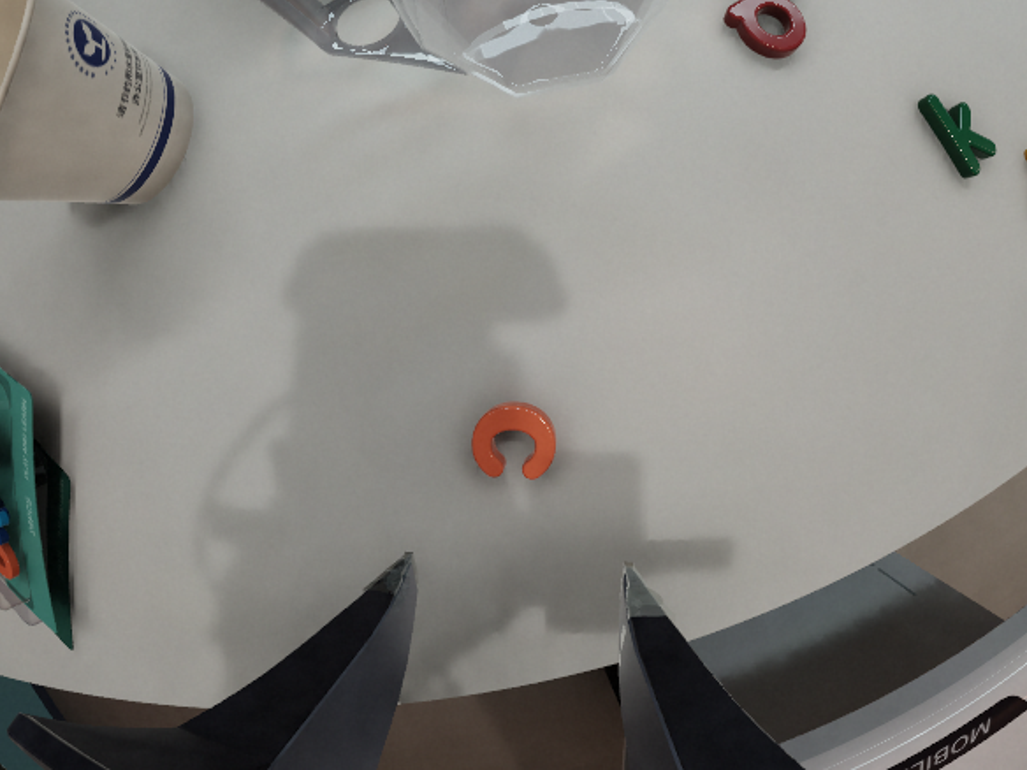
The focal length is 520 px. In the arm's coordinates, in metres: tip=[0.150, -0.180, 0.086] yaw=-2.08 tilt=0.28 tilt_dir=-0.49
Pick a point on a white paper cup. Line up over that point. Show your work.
White paper cup: at (37, 127)
Spot straight below the gripper: (536, 497)
Gap right in the image ≈ -0.126 m
Gap up in the image ≈ 0.105 m
Image right, in the arm's axes = (cos(yaw), sin(yaw)) = (cos(-2.08), sin(-2.08)) = (-0.487, -0.873)
Image up, in the arm's axes = (-sin(yaw), cos(yaw)) = (0.873, -0.487)
Move = gap right * image right + gap up * image up = -0.126 * (-0.487, -0.873) + 0.105 * (0.873, -0.487) = (0.153, 0.059) m
Goal = tip + move = (0.150, -0.180) + (0.153, 0.059) = (0.303, -0.121) m
Distance to move = sqrt(0.153^2 + 0.059^2) = 0.164 m
Lined up to begin with (within 0.02 m)? 0.164 >= 0.02, so no
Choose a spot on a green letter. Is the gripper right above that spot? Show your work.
Green letter: at (952, 139)
Spot straight below the gripper: (536, 497)
Gap right in the image ≈ 0.137 m
Gap up in the image ≈ 0.116 m
Image right, in the arm's axes = (cos(yaw), sin(yaw)) = (cos(-2.08), sin(-2.08)) = (-0.487, -0.873)
Image up, in the arm's axes = (-sin(yaw), cos(yaw)) = (0.873, -0.487)
Move = gap right * image right + gap up * image up = 0.137 * (-0.487, -0.873) + 0.116 * (0.873, -0.487) = (0.035, -0.176) m
Goal = tip + move = (0.150, -0.180) + (0.035, -0.176) = (0.185, -0.356) m
Distance to move = sqrt(0.035^2 + (-0.176)^2) = 0.179 m
Lined up (within 0.02 m)? 0.179 >= 0.02, so no
